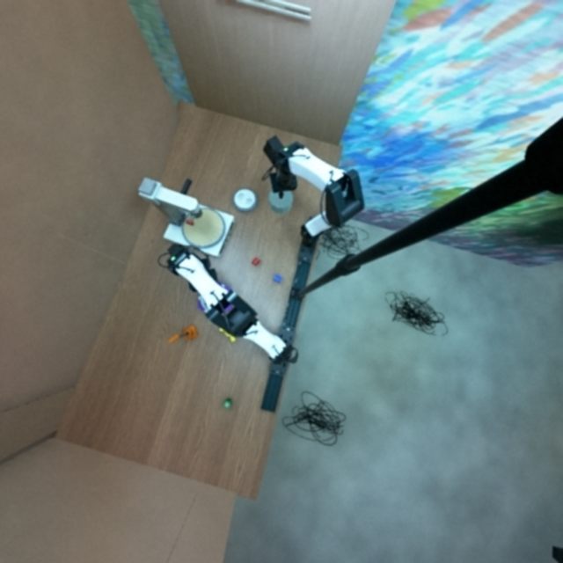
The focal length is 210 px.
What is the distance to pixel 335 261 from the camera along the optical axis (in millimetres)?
1745

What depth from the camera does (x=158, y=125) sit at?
913mm

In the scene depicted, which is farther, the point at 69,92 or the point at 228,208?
the point at 228,208

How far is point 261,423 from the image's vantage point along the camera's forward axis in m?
0.837

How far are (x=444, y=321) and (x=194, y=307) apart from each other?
6.288ft

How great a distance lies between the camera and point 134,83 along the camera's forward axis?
2.463ft

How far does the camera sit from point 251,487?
0.797 metres

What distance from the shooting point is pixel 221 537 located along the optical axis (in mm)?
627

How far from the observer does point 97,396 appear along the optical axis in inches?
32.37

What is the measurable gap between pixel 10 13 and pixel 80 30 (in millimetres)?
171

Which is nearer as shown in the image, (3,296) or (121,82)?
(3,296)

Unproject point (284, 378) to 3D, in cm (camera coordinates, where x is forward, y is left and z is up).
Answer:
(87.1, -1.3, -40.9)

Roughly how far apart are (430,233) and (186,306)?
91.5 cm

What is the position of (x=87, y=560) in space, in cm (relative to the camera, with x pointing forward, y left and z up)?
(49.2, 46.2, -66.5)

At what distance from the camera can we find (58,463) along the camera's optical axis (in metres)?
0.700

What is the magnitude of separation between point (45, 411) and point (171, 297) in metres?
0.547

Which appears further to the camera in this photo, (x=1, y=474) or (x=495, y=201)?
(x=1, y=474)
